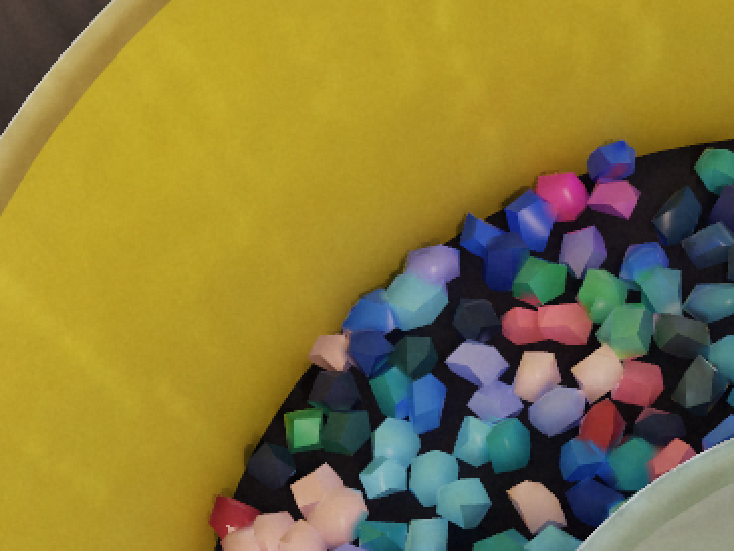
- the depth at the spot at pixel (495,29) (cm)? Reply in plain English.
- It's roughly 33.8 centimetres from the lens.
- The spot at pixel (420,241) closer than 60 centimetres to the lens? (Y/N)
- Y.
- From where this photo was taken, how far away is the spot at pixel (462,434) (cm)? Reply in plain English.
- That's 34.1 centimetres.
- Say whether the spot at pixel (5,352) is located less than 55 centimetres from the camera that shot this. (Y/N)
- Y.
- The spot at pixel (706,124) is how far from the camera (cm)? Reply in plain English.
- Roughly 35.3 centimetres from the viewpoint.
- Depth to the spot at pixel (378,223), please. Answer in cm. Reply in plain English.
- It's roughly 34.9 centimetres from the lens.
- The spot at pixel (5,352) from the spot at pixel (706,124), distance (cm)? Reply in plain English.
- roughly 9.1 centimetres
